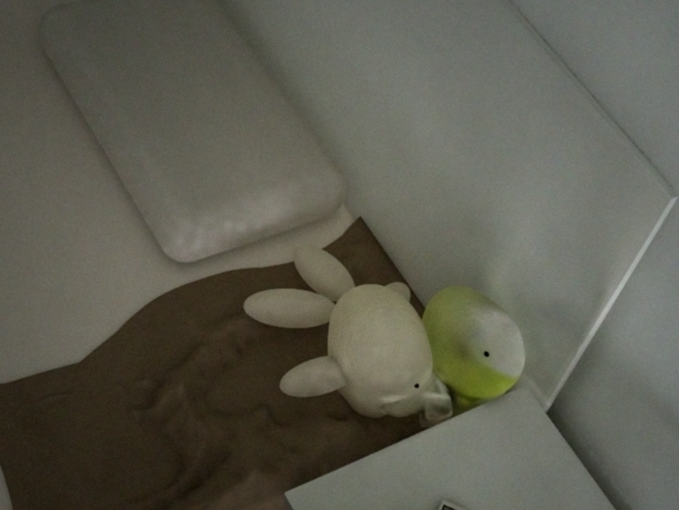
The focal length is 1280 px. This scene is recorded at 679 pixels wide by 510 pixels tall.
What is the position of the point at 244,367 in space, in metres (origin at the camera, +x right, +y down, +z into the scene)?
(-0.164, 0.194, 2.209)

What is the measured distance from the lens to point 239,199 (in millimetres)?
2297

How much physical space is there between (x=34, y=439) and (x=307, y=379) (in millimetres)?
448

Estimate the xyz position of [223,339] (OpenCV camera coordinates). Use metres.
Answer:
(-0.200, 0.146, 2.208)

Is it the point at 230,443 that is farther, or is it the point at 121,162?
the point at 121,162

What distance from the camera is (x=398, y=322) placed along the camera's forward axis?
2.020 meters

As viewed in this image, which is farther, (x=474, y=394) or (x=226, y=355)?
(x=226, y=355)

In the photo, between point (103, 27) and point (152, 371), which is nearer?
point (152, 371)

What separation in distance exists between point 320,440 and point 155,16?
977 millimetres

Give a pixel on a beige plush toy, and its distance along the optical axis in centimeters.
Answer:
(373, 335), 201.7 centimeters

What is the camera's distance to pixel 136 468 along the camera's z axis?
205.4 centimetres

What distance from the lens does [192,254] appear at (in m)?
2.270

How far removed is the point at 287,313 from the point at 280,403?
0.504 feet

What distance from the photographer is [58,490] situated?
200.6cm

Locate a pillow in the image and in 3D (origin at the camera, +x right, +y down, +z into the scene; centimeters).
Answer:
(143, 66), at (-37.5, -36.0, 245.6)

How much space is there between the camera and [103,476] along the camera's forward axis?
80.12 inches

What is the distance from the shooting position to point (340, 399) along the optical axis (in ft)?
7.067

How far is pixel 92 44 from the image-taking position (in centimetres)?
246.8

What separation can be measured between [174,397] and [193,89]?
64.2 cm
